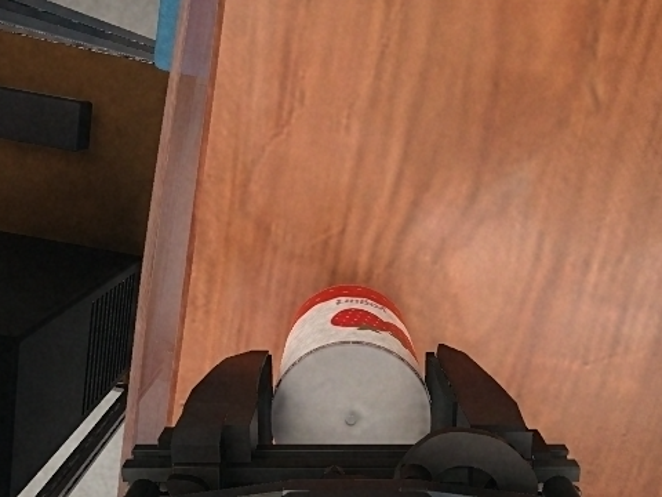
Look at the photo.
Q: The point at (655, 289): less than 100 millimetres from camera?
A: nope
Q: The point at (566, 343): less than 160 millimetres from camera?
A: nope
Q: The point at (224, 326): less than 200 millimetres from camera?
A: nope
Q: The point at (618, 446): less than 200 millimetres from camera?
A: nope
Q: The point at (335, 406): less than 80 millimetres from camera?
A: nope
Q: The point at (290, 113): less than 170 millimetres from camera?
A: nope
